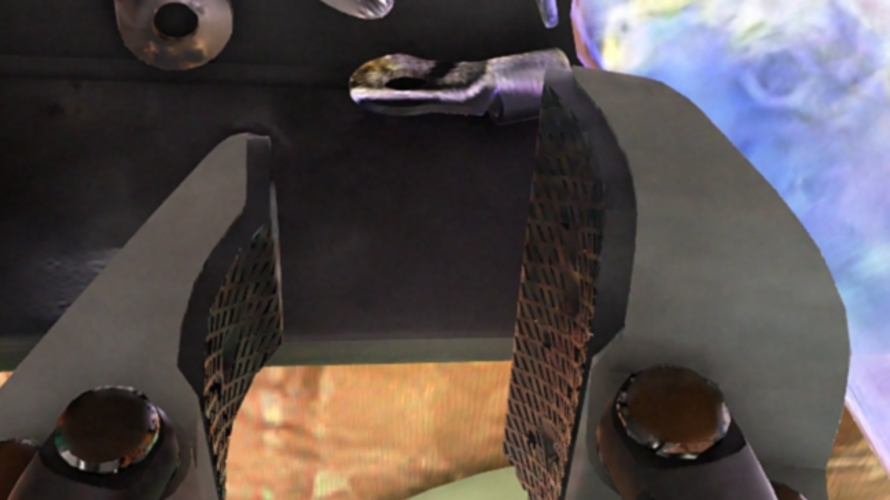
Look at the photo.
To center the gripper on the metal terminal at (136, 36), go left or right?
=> left
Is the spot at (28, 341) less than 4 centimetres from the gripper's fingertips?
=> no
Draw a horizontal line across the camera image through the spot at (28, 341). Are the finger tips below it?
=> no
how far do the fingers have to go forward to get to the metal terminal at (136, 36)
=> approx. 0.073 metres
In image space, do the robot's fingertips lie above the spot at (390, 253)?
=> yes
